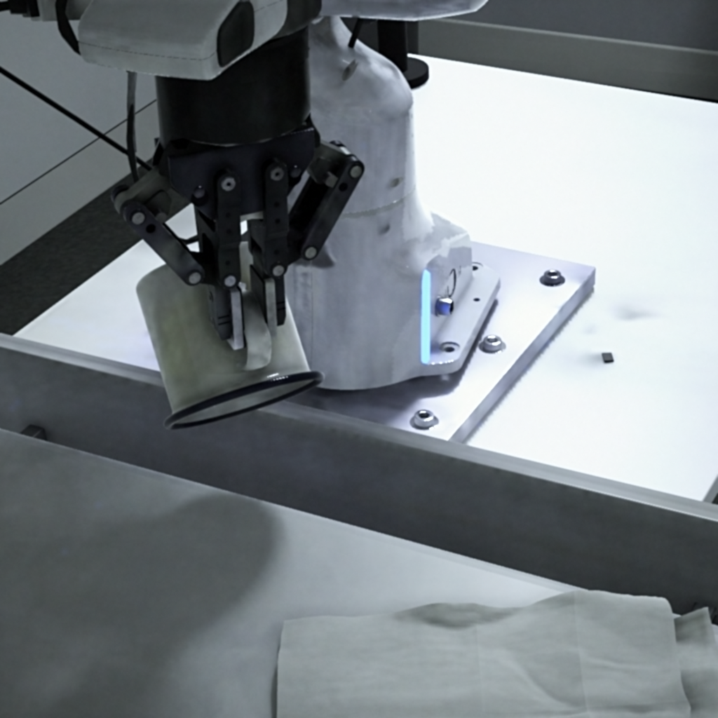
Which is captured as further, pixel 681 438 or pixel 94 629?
pixel 681 438

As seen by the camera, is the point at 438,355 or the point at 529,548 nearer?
the point at 529,548

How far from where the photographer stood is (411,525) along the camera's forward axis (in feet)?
3.67

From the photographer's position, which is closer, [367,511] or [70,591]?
[70,591]

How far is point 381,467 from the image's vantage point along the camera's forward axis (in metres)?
1.10

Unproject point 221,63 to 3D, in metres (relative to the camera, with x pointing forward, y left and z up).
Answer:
(0.693, 0.058, 0.126)

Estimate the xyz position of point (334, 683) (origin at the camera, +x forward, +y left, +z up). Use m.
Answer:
(0.791, 0.012, -0.158)

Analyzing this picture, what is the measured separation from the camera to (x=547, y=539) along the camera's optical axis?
3.499 feet

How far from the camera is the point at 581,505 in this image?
40.89 inches

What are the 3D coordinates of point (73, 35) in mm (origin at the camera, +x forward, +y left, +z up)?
(770, 135, 153)

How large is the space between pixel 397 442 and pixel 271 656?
0.963ft

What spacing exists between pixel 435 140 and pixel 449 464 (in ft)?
2.29

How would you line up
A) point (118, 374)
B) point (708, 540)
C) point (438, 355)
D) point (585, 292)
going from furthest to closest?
point (585, 292)
point (438, 355)
point (118, 374)
point (708, 540)

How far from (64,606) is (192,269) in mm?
198

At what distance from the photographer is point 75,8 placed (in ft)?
2.60

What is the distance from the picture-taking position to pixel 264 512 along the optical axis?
3.028 ft

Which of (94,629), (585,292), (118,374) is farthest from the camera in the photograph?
(585,292)

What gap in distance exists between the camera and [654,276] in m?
1.44

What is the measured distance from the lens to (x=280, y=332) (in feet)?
2.90

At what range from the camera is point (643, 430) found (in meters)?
1.24

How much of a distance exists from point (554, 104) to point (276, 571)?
3.309 feet

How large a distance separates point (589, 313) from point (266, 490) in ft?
1.22

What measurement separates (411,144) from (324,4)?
13.4 cm
